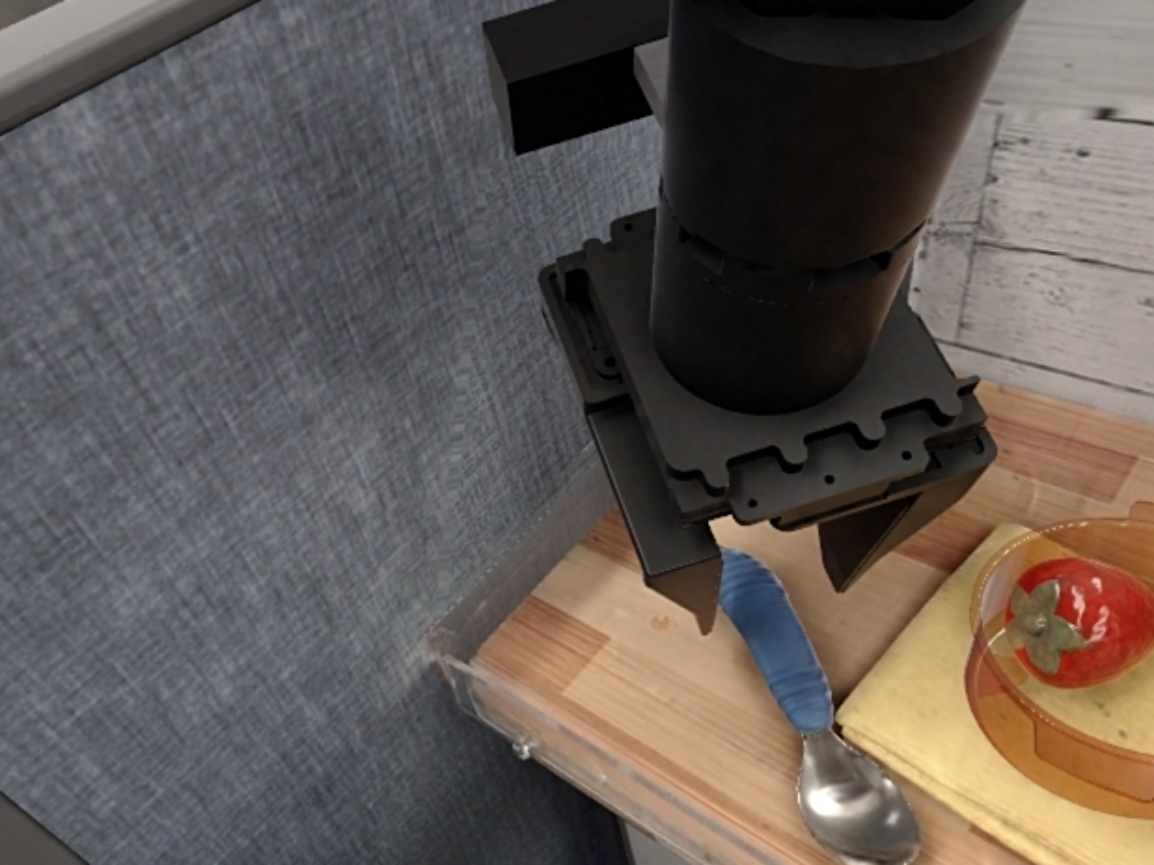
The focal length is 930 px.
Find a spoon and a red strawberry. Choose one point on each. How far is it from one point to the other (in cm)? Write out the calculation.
Spoon: at (843, 823), depth ≈ 28.8 cm
Red strawberry: at (1097, 621), depth ≈ 26.8 cm
Difference across the image ≈ 9.2 cm
Depth difference = 28.8 − 26.8 = 2.0 cm
Distance = √(difference across the image² + depth difference²) = √(9.2² + 2.0²) = 9.4 cm
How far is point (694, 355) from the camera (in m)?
0.22
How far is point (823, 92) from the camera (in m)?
0.14
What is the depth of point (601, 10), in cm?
25.1
